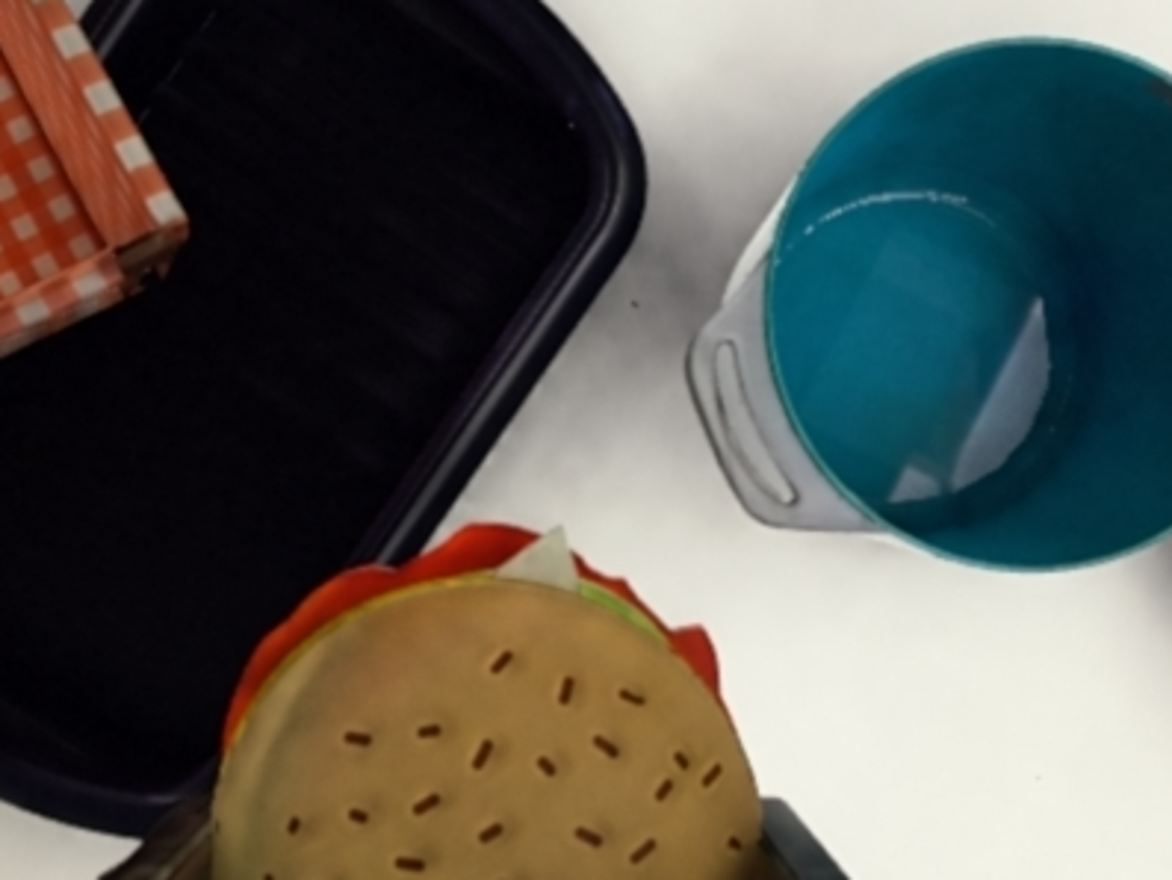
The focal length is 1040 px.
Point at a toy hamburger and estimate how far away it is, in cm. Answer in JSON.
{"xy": [553, 804], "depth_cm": 10.6}
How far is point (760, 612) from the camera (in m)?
0.302
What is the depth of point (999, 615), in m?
0.302
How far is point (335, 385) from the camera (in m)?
0.299
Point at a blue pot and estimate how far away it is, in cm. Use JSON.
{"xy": [925, 270], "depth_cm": 29.7}
